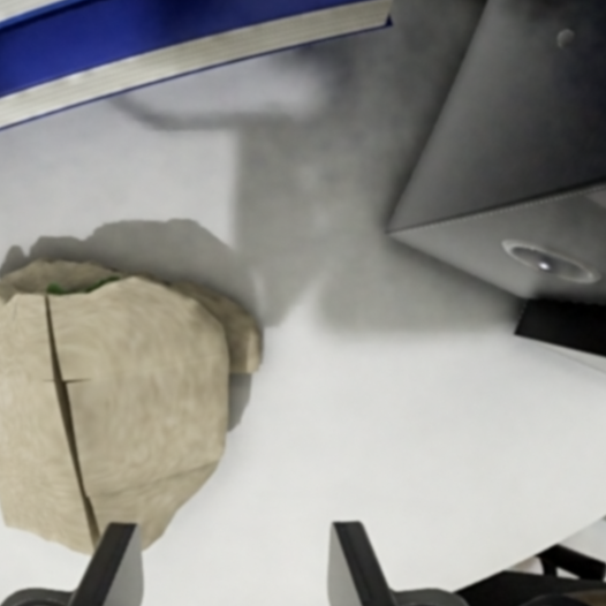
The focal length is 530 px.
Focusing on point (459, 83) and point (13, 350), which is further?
point (459, 83)

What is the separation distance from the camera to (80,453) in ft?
0.515

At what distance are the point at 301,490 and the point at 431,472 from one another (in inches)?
2.22

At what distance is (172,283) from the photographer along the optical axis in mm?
204

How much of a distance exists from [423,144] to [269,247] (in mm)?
78

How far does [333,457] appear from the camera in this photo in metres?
0.220

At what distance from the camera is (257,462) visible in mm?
217

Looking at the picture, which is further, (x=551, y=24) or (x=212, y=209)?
(x=212, y=209)

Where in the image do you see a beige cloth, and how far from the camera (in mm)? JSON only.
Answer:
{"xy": [128, 417], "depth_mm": 163}

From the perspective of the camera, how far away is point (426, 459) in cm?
22.5

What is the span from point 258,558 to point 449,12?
0.259 m

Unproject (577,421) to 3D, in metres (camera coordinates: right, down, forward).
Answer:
(0.131, 0.062, 0.232)

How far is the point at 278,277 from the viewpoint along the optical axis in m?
0.212

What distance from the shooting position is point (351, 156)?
21.1 centimetres

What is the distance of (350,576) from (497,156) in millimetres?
101

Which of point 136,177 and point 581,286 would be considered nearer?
point 581,286

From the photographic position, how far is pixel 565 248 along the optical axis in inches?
4.71

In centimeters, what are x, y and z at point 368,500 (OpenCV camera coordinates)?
(2.9, 8.7, 22.3)
